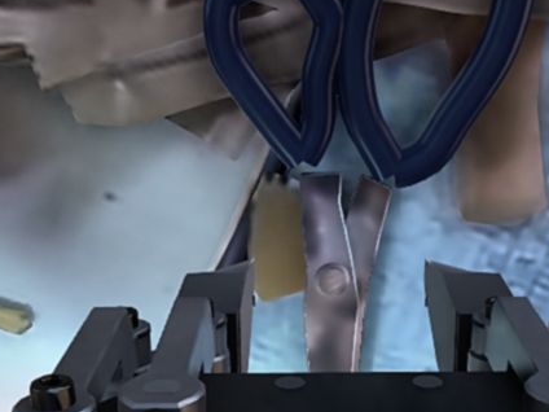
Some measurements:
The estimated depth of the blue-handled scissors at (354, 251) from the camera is 27 centimetres.
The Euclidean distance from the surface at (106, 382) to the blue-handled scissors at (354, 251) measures 14 centimetres.
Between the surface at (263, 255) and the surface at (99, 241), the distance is 5 centimetres.
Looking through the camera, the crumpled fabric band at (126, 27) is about 26 centimetres away.
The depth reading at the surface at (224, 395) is 14 centimetres.
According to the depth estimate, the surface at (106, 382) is 14 centimetres from the camera.
